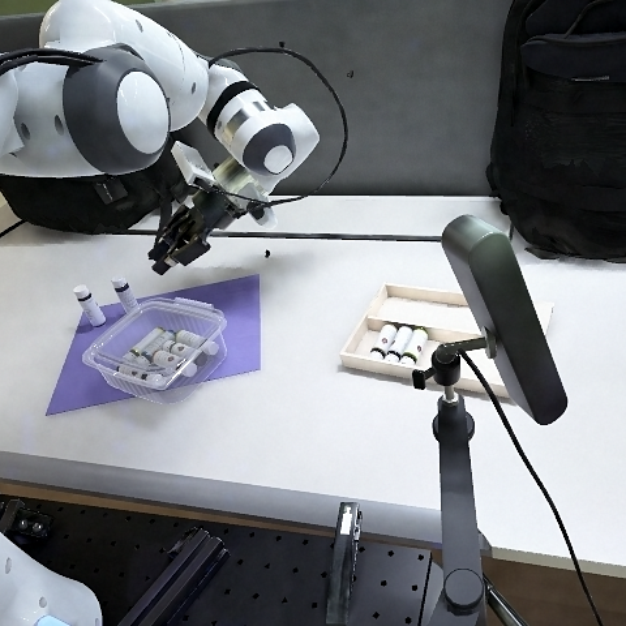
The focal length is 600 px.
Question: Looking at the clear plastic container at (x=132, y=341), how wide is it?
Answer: 180 millimetres.

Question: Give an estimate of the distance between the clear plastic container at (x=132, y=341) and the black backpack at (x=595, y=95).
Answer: 801 millimetres.

